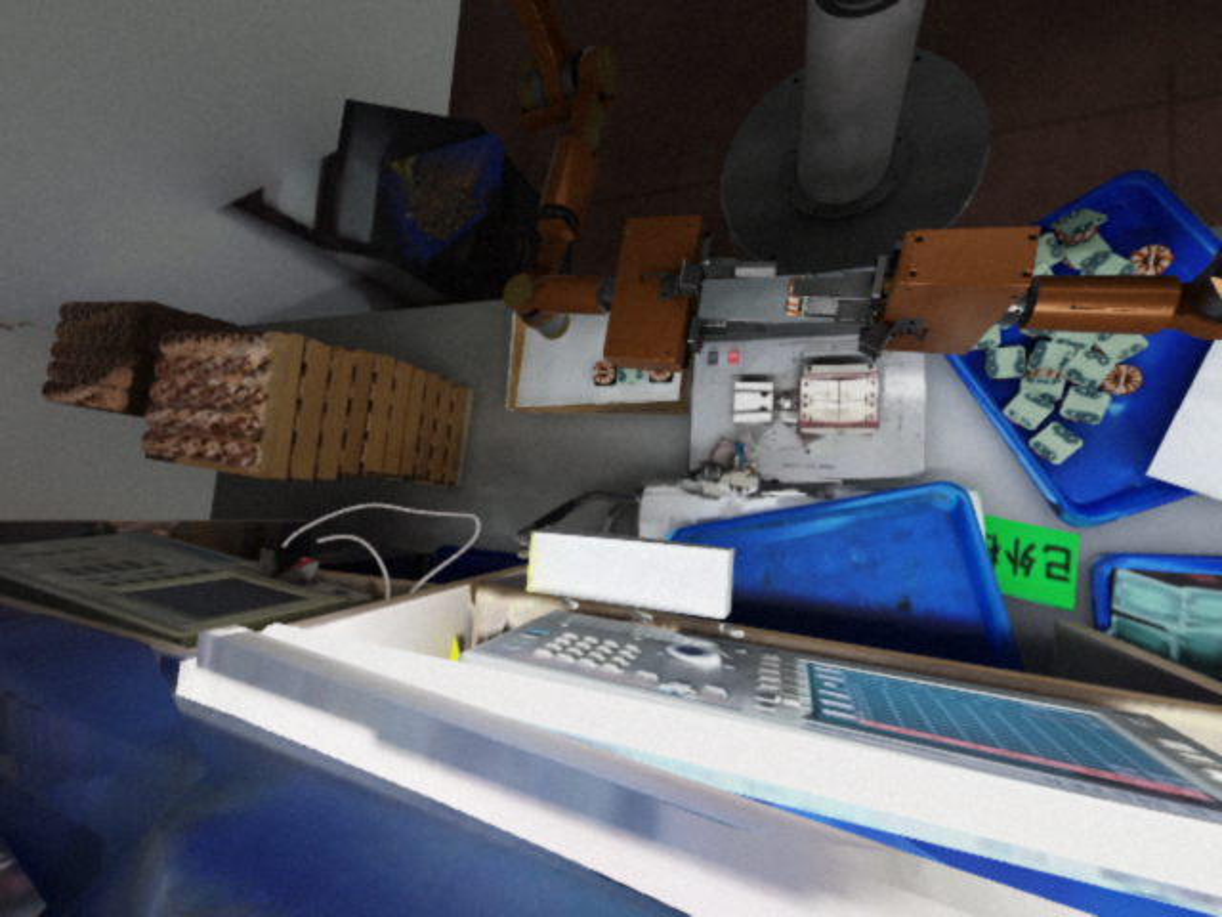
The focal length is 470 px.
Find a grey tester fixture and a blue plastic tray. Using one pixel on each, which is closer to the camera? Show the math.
Grey tester fixture: at (741, 398), depth ≈ 58.0 cm
Blue plastic tray: at (1074, 493), depth ≈ 52.2 cm
Compare the depths: 52.2 < 58.0
Closer: blue plastic tray
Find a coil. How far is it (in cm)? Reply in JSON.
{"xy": [1091, 373], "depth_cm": 51.3}
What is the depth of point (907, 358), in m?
0.55
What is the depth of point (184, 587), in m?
0.45
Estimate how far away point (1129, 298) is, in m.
0.35
